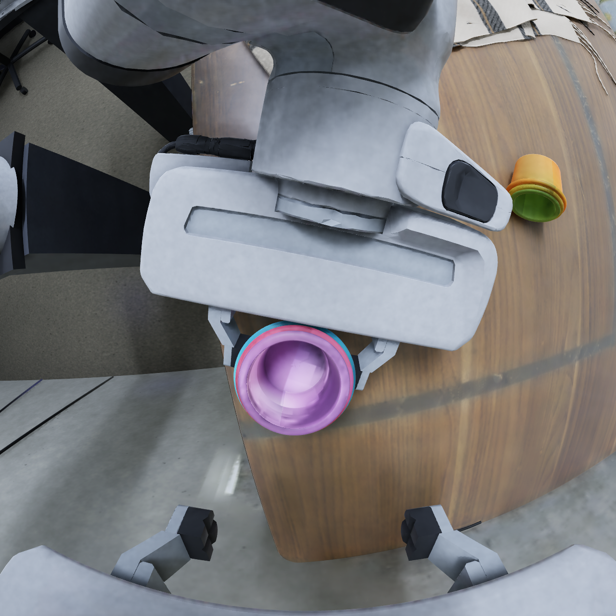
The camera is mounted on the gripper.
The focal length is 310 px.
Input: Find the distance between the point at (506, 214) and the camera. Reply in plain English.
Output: Around 5 inches.
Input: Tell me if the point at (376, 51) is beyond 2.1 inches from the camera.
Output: yes
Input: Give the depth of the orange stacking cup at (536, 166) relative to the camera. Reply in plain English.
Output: Roughly 8 inches.
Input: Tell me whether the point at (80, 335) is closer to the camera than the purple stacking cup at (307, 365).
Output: no
